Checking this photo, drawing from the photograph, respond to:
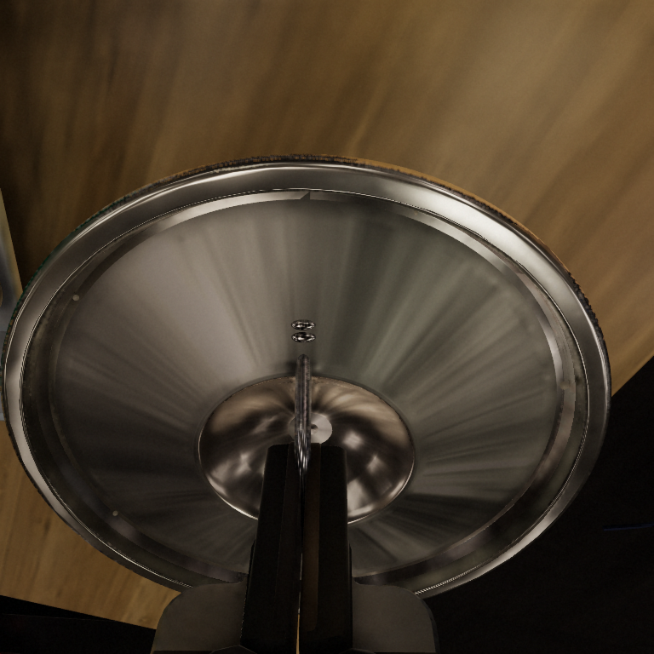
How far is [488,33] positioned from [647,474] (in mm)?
1591

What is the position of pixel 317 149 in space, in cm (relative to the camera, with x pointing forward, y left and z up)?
(16.6, 0.3, 5.3)

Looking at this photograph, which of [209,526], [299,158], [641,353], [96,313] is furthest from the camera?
[641,353]

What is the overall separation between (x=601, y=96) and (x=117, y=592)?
0.324 m

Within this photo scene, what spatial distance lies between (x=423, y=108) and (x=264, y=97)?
0.149 ft

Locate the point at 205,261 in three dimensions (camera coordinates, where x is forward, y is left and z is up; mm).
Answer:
(95, 21, 11)

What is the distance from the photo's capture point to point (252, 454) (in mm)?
121

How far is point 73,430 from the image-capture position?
0.388ft

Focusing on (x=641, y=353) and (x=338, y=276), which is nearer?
(x=338, y=276)

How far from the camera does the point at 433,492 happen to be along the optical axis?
0.396ft

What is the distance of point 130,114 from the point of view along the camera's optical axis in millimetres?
160

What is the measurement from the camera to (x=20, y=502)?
263 mm

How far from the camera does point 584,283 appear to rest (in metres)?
0.192

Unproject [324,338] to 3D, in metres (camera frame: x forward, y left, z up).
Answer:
(0.098, 0.001, -0.002)

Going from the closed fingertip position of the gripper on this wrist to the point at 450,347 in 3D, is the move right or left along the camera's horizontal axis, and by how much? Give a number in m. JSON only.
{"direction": "right", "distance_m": 0.027}

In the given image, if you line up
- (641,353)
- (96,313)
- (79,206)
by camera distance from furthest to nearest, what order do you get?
(641,353) > (79,206) > (96,313)

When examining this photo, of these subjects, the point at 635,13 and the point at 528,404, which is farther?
the point at 635,13

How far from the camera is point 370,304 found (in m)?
0.097

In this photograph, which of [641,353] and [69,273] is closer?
[69,273]

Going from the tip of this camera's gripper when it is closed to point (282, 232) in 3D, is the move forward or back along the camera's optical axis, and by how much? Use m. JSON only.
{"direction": "back", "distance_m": 0.018}

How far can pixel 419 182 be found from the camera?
8.2 centimetres

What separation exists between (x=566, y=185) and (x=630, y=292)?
0.050 meters

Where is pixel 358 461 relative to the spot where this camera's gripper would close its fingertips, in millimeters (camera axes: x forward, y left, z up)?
(12, -11, 1)

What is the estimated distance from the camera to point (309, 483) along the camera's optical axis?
0.095m

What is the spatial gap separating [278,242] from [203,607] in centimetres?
5.7

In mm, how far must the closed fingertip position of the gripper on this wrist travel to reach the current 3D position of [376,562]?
47
